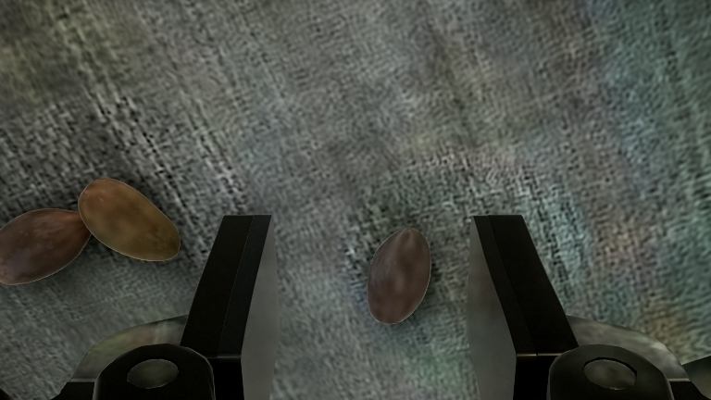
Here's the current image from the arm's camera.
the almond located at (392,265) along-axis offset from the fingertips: 0.7 cm
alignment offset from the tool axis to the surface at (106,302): left by 4.8 cm / down by 1.5 cm
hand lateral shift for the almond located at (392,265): right by 0.3 cm
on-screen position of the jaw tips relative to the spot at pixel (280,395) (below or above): above
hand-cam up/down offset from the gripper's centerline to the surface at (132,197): up by 1.0 cm
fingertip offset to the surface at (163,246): left by 3.4 cm / up by 0.1 cm / forward by 0.7 cm
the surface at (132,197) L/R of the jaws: left
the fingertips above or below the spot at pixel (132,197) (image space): below
